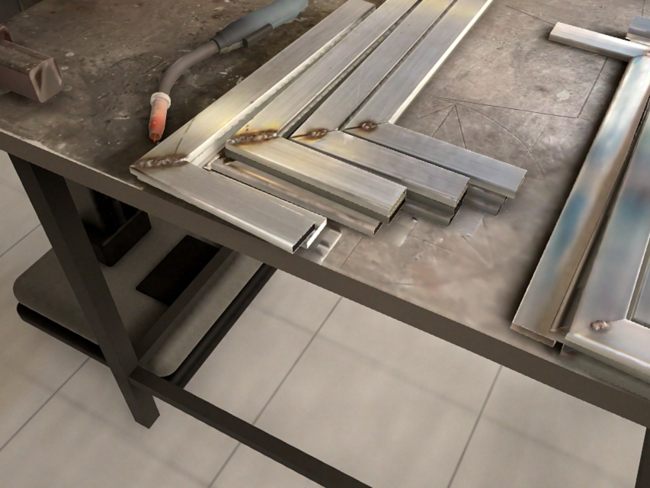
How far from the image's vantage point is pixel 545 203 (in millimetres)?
649

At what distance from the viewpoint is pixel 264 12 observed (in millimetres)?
846

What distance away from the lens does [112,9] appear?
0.91m

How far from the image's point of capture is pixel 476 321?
1.797 ft

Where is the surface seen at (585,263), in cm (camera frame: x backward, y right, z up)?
(-56.7, 24.1, -1.8)

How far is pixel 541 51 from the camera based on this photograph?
0.85 meters

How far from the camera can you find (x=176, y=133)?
0.67m

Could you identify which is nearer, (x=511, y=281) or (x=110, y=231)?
(x=511, y=281)

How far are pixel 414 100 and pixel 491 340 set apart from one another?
1.150 feet

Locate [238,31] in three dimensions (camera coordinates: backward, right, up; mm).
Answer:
(-820, -114, 279)

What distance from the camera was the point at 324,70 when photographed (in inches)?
29.82

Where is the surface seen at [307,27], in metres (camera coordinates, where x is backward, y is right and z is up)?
(-0.885, -0.025, 0.308)

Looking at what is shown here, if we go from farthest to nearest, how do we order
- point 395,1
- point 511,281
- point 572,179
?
point 395,1
point 572,179
point 511,281

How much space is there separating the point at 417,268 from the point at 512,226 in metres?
0.12

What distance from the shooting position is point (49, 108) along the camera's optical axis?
0.75m

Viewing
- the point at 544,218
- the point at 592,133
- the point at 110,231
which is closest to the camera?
the point at 544,218

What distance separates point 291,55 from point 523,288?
413mm

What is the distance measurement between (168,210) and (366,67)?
300 millimetres

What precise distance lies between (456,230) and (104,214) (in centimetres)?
102.9

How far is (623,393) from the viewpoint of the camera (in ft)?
1.65

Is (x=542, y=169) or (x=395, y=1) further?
(x=395, y=1)

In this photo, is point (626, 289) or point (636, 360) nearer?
point (636, 360)

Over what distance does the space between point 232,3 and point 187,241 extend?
0.76 m
